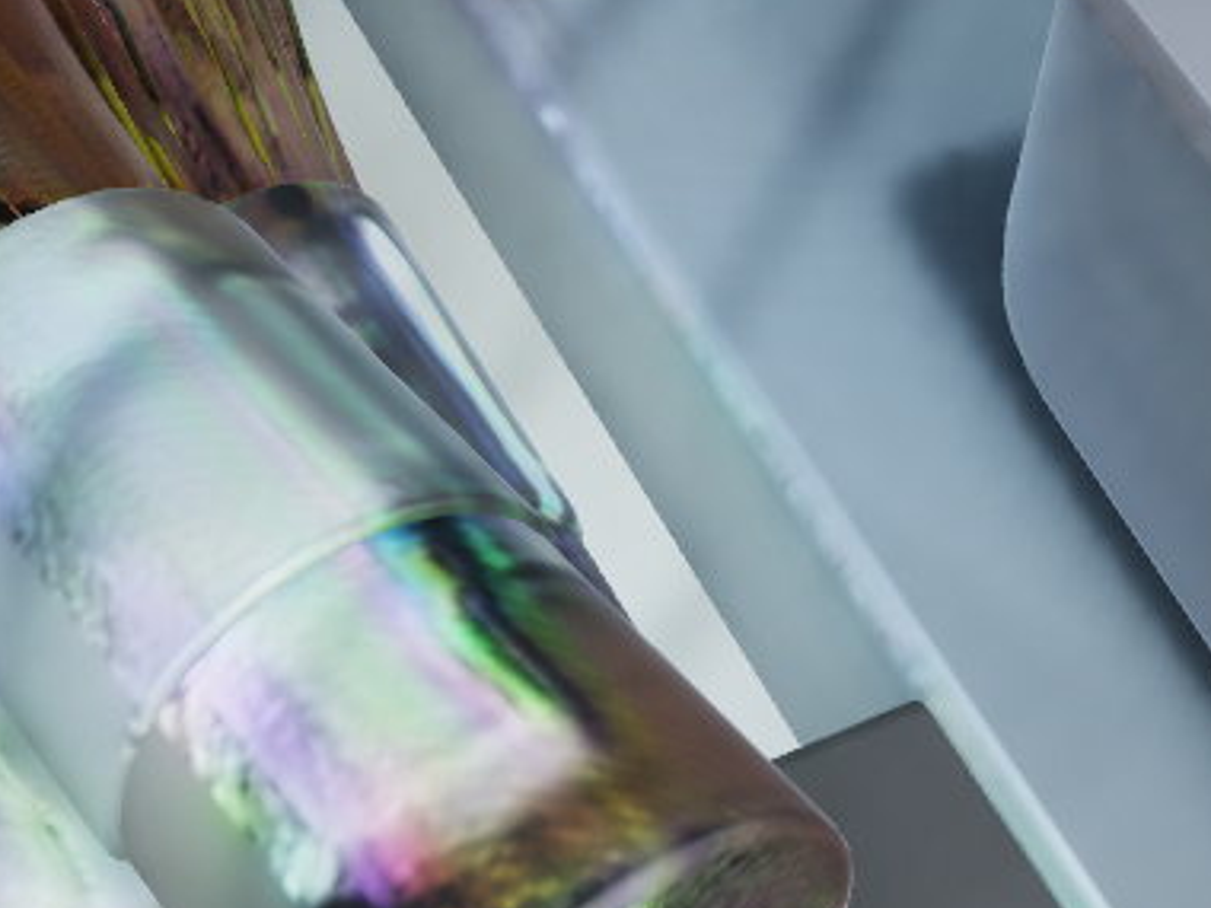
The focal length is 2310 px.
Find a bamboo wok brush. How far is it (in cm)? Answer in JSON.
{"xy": [403, 759], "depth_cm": 22.9}
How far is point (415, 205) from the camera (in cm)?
40.5
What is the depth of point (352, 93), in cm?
42.1
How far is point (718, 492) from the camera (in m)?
0.341
